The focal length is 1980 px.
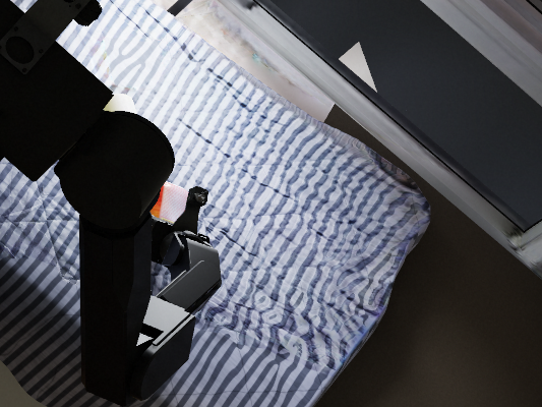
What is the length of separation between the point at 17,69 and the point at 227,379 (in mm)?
925

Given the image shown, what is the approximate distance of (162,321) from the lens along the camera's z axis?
287.9 centimetres

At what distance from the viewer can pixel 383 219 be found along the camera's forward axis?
11.682 ft

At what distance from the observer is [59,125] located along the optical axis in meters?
2.504

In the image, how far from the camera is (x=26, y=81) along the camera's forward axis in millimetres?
2506

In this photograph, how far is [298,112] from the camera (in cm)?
360.8

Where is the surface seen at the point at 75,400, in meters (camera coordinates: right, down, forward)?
(-0.322, 0.324, 3.263)

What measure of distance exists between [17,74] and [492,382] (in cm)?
142.8

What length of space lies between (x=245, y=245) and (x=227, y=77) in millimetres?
337

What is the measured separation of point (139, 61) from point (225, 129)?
19.4 cm

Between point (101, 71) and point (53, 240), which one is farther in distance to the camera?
point (101, 71)

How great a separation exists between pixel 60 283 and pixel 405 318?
2.337 feet

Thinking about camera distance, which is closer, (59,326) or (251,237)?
(59,326)

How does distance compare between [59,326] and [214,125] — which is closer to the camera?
[59,326]

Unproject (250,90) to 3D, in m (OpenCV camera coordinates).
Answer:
(-0.037, -0.205, 3.578)

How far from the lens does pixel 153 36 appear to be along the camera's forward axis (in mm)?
3518

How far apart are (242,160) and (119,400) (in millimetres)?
789

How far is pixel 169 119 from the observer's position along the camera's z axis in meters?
3.454

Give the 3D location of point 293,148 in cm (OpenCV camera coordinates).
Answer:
(4.0, -10.0, 356.6)

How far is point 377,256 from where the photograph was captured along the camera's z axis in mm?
3519

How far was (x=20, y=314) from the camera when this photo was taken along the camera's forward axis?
10.454ft
